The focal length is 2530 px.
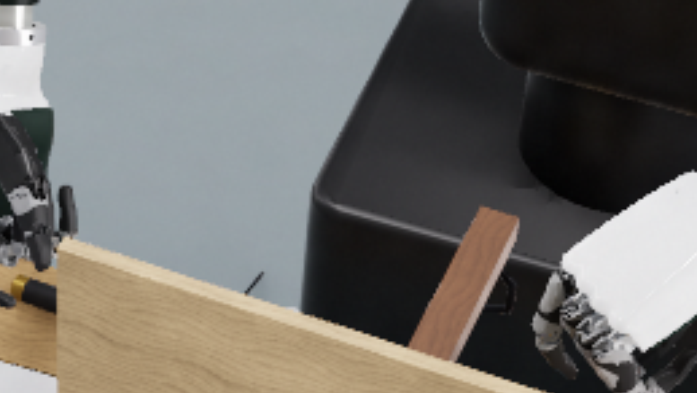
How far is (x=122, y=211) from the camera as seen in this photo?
2.933 meters

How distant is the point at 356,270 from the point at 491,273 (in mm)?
541

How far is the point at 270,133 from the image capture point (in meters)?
3.056

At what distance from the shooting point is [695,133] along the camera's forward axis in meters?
1.797

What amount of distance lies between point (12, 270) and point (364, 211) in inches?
10.08

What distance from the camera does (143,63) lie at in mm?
3134

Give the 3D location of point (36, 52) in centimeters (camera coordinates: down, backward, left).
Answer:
(-9.6, -168.7, 20.7)

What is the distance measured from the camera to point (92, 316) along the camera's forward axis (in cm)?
131.7

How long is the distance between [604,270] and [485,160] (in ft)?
1.696

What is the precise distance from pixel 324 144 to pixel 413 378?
1798 millimetres

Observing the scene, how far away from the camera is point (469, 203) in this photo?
72.02 inches

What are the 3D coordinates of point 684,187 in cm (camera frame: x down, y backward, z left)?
(-0.5, -136.5, -18.2)

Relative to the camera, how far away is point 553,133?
1816 millimetres

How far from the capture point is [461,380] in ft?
4.093

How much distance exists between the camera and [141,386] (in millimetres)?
1338

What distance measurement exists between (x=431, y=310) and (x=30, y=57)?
0.498m

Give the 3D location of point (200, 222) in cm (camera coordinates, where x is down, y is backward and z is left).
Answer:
(3.0, -293.0, 17.1)
